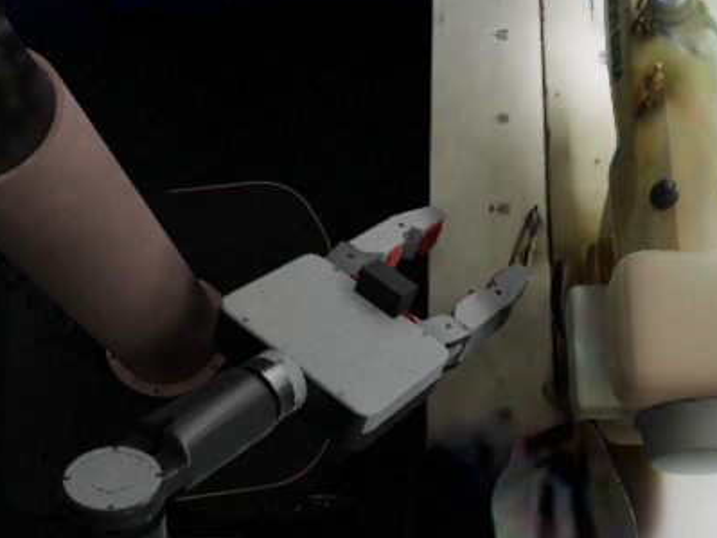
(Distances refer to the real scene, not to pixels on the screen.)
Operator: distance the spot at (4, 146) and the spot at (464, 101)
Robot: approx 0.441 m
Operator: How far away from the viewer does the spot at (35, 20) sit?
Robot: It's roughly 1.973 m from the lens.
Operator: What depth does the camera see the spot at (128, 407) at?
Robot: The camera is 1.457 m from the spot at (128, 407).
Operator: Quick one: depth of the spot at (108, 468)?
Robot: 0.592 m from the camera.
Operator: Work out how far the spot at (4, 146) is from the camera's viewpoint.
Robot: Looks like 0.905 m.
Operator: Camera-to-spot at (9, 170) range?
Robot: Its depth is about 0.931 m.
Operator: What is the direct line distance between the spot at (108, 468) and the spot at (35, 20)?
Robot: It's about 1.570 m.
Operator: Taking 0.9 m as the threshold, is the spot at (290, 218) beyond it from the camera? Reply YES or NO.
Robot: YES
